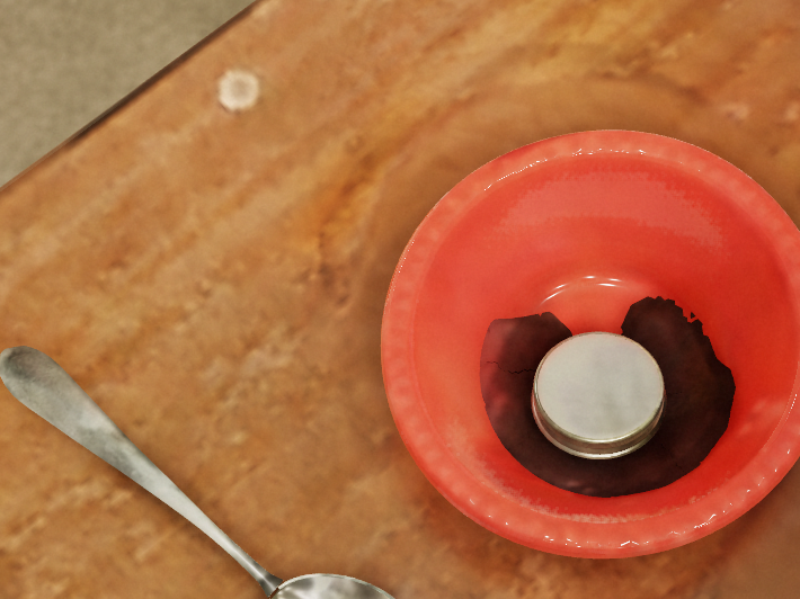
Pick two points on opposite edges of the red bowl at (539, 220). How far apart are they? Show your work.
Actual size ≈ 14.4 cm
Opposite edges: (607, 130), (607, 558)
Size in pixels = 558 - 130 = 428 px
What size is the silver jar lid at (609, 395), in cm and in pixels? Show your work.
Actual size ≈ 4.4 cm
Opposite edges: (532, 395), (665, 395)
Size in pixels = 665 - 532 = 133 px
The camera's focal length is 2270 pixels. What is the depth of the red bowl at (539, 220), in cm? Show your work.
Depth = focal length · actual size / size in pixels = 2270 · 14.4 / 428 = 76.4 cm
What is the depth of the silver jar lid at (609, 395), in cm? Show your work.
Depth = focal length · actual size / size in pixels = 2270 · 4.4 / 133 = 75.1 cm
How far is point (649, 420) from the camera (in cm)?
75.0
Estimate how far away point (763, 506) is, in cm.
76.1
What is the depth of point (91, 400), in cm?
79.2
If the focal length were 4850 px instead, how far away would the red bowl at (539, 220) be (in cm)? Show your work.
Depth = focal length · actual size / size in pixels = 4850 · 14.4 / 428 = 163.2 cm
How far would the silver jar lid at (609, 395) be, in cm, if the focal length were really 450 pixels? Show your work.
Depth = focal length · actual size / size in pixels = 450 · 4.4 / 133 = 14.9 cm
